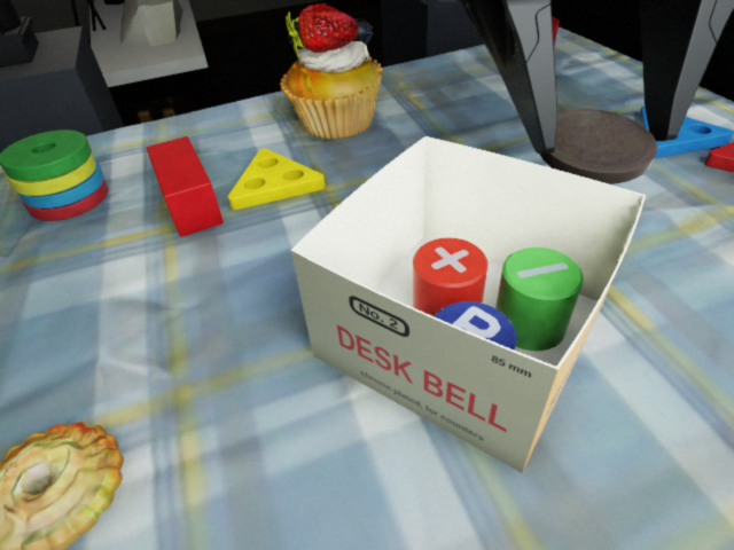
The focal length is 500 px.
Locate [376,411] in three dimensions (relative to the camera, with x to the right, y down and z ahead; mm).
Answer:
(4, 49, 178)

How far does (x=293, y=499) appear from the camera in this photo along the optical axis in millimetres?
157

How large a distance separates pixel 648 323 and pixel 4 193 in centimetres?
35.6

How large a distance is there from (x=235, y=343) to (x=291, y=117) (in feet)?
0.672

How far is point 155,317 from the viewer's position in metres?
0.218

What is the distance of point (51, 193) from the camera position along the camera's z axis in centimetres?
26.4

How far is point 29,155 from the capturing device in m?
0.264

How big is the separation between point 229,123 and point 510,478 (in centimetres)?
29.7

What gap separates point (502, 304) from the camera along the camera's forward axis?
18.5 centimetres

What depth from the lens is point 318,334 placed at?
18.2 centimetres

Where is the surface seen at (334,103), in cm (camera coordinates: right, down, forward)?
(-2.0, -10.3, 29.7)

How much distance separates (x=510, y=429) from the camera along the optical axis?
0.147m

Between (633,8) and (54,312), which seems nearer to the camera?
(54,312)

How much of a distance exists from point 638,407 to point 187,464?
0.156 metres

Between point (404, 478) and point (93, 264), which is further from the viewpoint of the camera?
point (93, 264)

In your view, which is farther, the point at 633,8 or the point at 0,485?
the point at 633,8

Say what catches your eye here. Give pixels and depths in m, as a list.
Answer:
- strawberry cupcake (342, 93): 0.297 m
- red block (189, 218): 0.253 m
- yellow triangle (288, 182): 0.276 m
- green cylinder (540, 313): 0.174 m

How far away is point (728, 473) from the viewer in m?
0.155
